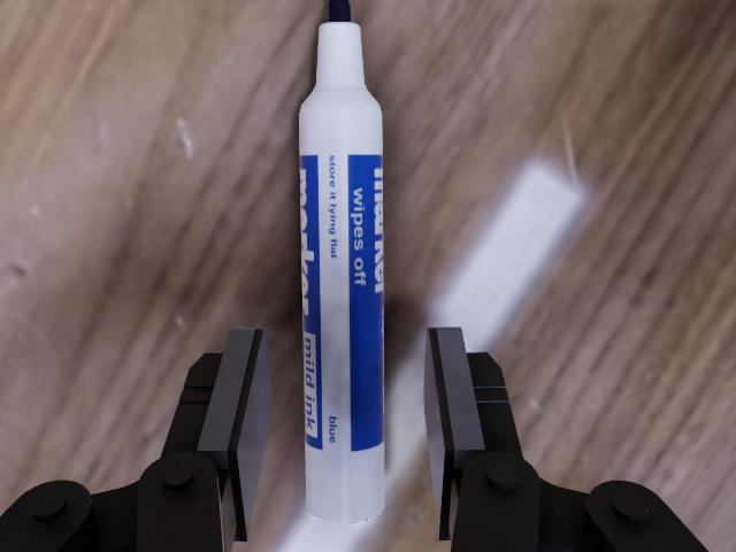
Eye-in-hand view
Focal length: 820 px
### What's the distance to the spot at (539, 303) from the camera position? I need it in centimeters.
Looks like 19.3 cm.

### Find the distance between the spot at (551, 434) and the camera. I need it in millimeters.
Its depth is about 197 mm.

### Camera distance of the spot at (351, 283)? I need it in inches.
Its depth is about 6.8 in.

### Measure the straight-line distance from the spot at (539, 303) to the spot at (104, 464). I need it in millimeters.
Estimated: 112 mm.

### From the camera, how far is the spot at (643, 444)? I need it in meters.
I'd estimate 0.198 m.

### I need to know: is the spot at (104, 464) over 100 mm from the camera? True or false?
True

